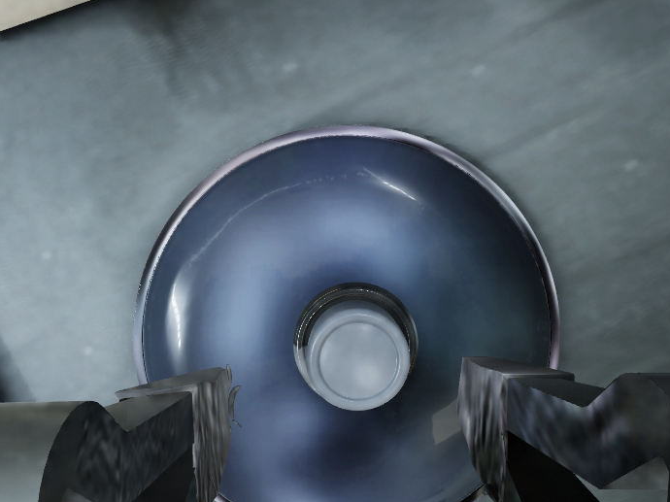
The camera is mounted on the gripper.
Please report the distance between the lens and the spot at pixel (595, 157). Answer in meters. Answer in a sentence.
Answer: The estimated depth of the spot at pixel (595, 157) from the camera is 0.181 metres.
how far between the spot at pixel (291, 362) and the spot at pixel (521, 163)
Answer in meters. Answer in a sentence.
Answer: The Euclidean distance from the spot at pixel (291, 362) to the spot at pixel (521, 163) measures 0.087 metres.
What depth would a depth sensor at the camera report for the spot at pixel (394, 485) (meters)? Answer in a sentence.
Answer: From the viewpoint of this photo, the spot at pixel (394, 485) is 0.175 metres away.
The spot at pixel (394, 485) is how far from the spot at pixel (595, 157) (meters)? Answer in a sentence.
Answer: Between the spot at pixel (595, 157) and the spot at pixel (394, 485), the distance is 0.109 metres.
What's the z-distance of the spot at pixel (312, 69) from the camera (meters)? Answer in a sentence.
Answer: In camera coordinates, the spot at pixel (312, 69) has a depth of 0.177 metres.
